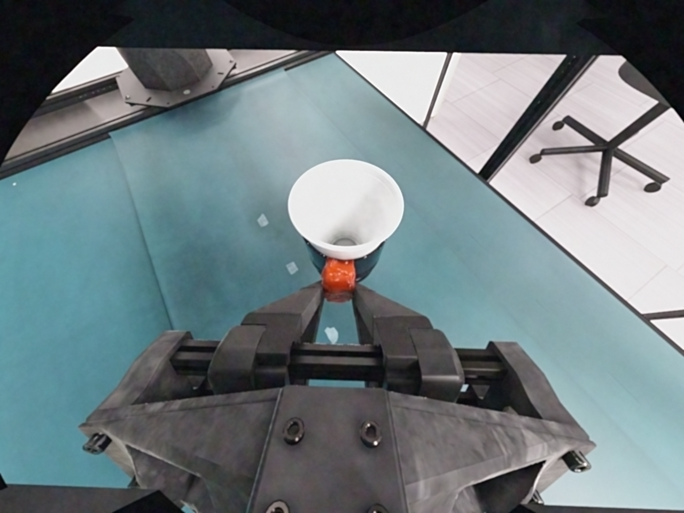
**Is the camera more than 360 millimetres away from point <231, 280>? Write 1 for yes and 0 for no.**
0

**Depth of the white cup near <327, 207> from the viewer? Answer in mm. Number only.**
195

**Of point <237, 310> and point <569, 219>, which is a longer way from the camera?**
point <569, 219>

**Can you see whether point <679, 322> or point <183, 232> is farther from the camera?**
point <679, 322>

